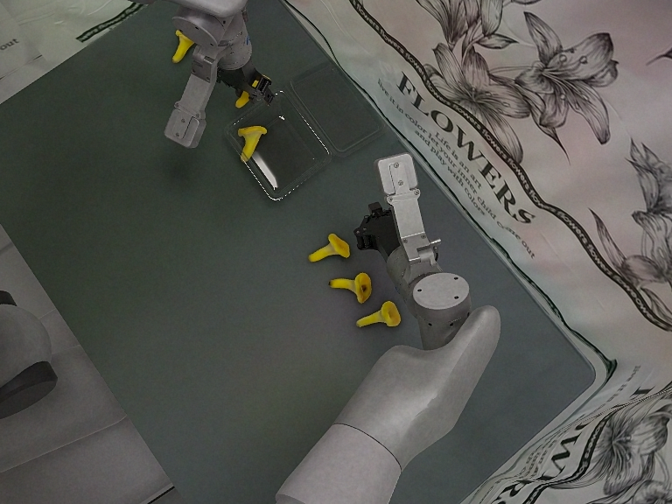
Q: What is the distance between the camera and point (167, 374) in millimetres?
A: about 1003 mm
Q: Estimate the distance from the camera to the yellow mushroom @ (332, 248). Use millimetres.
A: about 1033 mm
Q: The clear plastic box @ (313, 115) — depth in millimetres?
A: about 1089 mm
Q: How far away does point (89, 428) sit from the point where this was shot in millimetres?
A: about 1258 mm
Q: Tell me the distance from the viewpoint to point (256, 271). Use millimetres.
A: about 1044 mm
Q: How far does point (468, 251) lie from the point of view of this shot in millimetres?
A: about 1053 mm
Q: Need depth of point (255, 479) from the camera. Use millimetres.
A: about 964 mm
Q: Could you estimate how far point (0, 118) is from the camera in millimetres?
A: about 1112 mm
